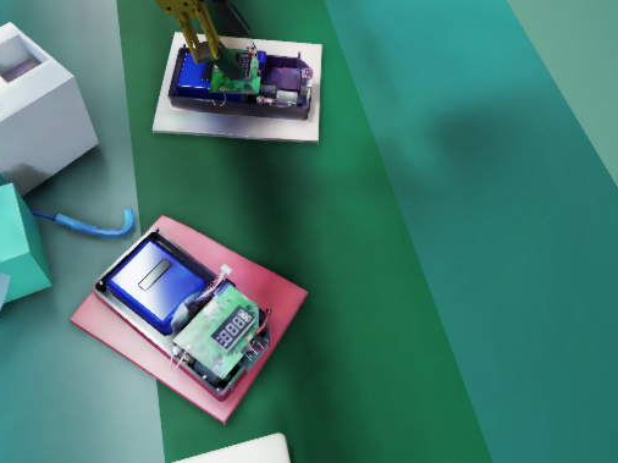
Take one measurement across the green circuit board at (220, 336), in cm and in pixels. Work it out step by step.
True size: about 6.8 cm
Endpoints: (196, 316), (242, 355)
Size in pixels = sqrt((242 - 196)^2 + (355 - 316)^2) = 60 px
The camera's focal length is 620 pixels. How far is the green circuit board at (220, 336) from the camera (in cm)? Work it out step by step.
Depth = focal length * true size / size in pixels = 620 * 6.8 / 60 = 70.3 cm
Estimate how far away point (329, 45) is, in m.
1.015
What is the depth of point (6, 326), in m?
0.701
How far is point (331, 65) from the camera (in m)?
0.990
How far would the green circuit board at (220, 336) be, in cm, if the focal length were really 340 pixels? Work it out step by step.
Depth = focal length * true size / size in pixels = 340 * 6.8 / 60 = 38.5 cm
